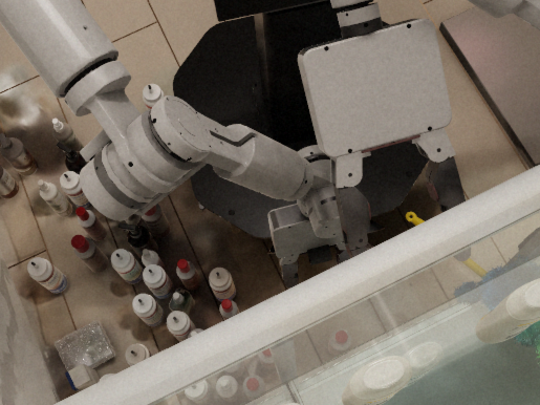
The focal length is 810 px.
From the viewpoint of this shot, is the red topped bottle @ [92, 259] under 1 meter away? (Y/N)

N.

Please determine how far apart the red topped bottle @ [92, 259] and pixel [302, 12] are.

0.84 meters.

Let me know the depth of the white squeeze bottle @ [163, 293].

1.84 meters.

